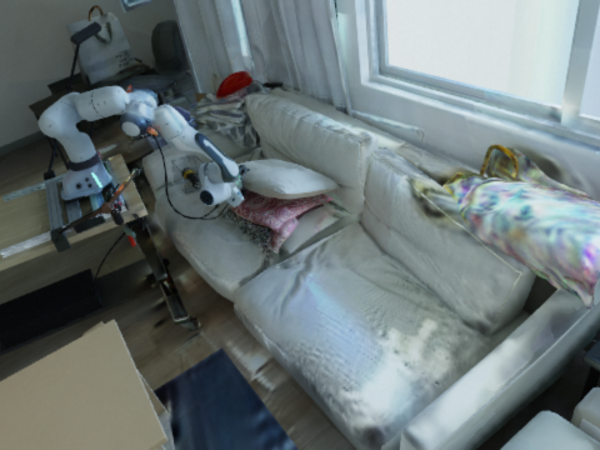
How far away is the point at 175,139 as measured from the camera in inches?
76.16

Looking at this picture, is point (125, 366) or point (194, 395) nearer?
point (125, 366)

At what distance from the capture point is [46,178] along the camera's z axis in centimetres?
230.0

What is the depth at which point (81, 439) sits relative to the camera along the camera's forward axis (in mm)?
995

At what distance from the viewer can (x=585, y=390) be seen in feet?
5.140

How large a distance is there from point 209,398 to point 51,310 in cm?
119.1

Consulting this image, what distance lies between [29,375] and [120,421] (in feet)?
0.994

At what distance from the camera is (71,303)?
2.374m

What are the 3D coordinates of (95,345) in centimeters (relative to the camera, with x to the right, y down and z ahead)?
(-49.6, 29.3, 119.6)

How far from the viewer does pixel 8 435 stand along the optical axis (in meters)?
1.025

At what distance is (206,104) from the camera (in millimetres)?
2881

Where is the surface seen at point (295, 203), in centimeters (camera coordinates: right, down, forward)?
(-2.1, -9.8, 225.3)

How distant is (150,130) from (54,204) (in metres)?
0.605

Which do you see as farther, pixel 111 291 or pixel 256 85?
pixel 256 85

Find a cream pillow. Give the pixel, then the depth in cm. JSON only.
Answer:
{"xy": [304, 180], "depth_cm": 221.1}

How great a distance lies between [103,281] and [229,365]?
124.4 centimetres

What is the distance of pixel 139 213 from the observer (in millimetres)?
2004
